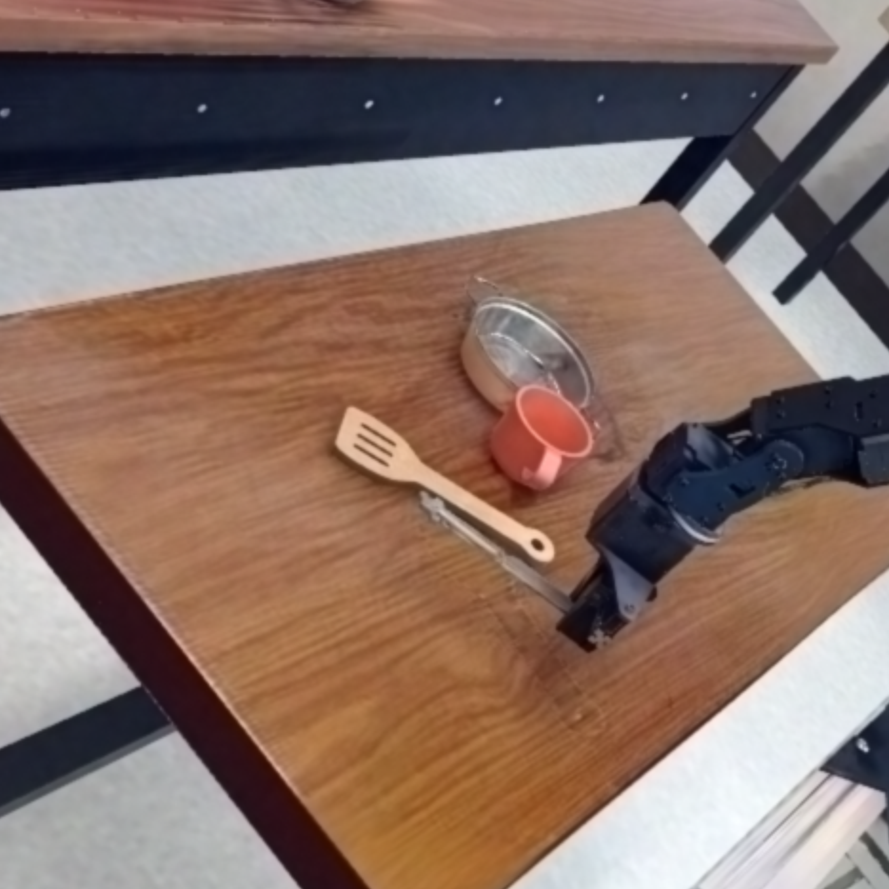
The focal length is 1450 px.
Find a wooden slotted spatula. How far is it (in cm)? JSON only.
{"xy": [375, 440], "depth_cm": 86.3}
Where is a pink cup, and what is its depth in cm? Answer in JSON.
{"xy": [541, 425], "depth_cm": 96.6}
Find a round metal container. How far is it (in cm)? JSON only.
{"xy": [507, 360], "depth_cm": 101.9}
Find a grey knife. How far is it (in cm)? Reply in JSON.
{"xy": [486, 547], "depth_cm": 78.8}
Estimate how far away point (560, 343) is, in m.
1.03
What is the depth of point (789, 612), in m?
1.06
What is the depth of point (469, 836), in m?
0.74
